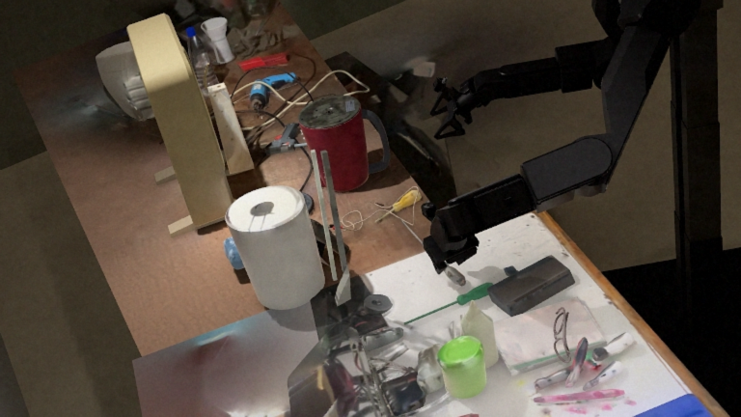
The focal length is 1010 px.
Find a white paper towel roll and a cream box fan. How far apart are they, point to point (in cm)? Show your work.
White paper towel roll: at (273, 234), depth ≈ 210.7 cm
Cream box fan: at (156, 41), depth ≈ 245.2 cm
Difference in the image plane ≈ 55.4 cm
Depth difference = 245.2 − 210.7 = 34.5 cm
Total distance = √(difference in the image plane² + depth difference²) = √(55.4² + 34.5²) = 65.3 cm
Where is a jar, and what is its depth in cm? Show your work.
Position in the image: (456, 365)
Edge pixels: (455, 337), (473, 396)
Apparent size = √((473 − 455)² + (396 − 337)²) = 62 px
Actual size ≈ 11.3 cm
Distance from the camera = focal length × actual size ÷ apparent size = 1010 × 11.3 ÷ 62 = 184.1 cm
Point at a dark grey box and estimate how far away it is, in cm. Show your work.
Position in the image: (526, 293)
Edge pixels: (493, 302), (561, 263)
Apparent size = √((561 − 493)² + (302 − 263)²) = 78 px
Actual size ≈ 17.0 cm
Distance from the camera = focal length × actual size ÷ apparent size = 1010 × 17.0 ÷ 78 = 220.1 cm
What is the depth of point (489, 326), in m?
1.89
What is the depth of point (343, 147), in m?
2.46
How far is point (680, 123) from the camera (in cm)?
243.3
